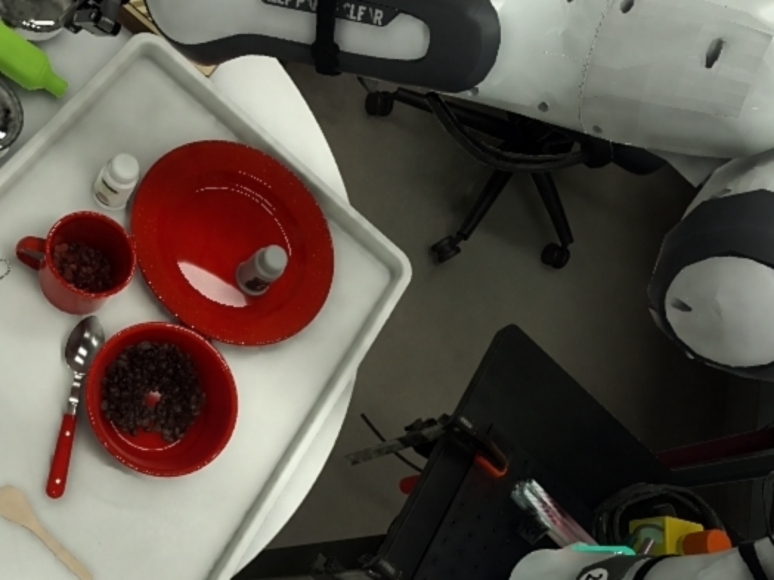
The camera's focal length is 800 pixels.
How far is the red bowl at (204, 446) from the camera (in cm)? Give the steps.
Physical span: about 16.2 cm
Edge pixels: (161, 322), (161, 476)
Span in pixels = 476 - 322 = 154 px
Distance from the camera = focal length * physical span / span in pixels = 800 * 16.2 / 154 = 84.2 cm
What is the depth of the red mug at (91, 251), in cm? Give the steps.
Physical span: about 10.7 cm
Edge pixels: (41, 287), (123, 229)
Span in pixels = sqrt((123 - 41)^2 + (287 - 229)^2) = 100 px
Distance from the camera = focal length * physical span / span in pixels = 800 * 10.7 / 100 = 85.6 cm
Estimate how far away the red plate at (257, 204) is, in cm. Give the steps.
Physical span: about 25.7 cm
Edge pixels: (153, 164), (310, 321)
Span in pixels = sqrt((310 - 153)^2 + (321 - 164)^2) = 222 px
Distance from the camera = focal length * physical span / span in pixels = 800 * 25.7 / 222 = 92.6 cm
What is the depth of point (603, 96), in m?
0.452
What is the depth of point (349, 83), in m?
2.082
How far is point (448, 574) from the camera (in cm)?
88.8
